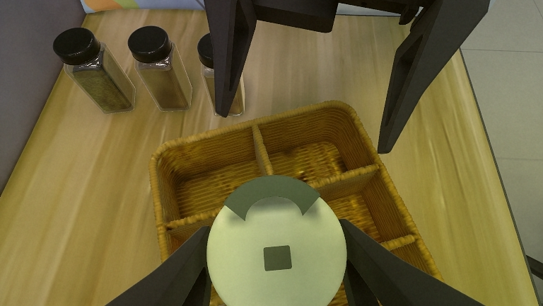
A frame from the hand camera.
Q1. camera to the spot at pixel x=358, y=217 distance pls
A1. 327mm.

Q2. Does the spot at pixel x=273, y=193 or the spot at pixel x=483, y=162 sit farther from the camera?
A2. The spot at pixel x=483, y=162.

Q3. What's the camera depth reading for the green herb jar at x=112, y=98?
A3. 366mm.

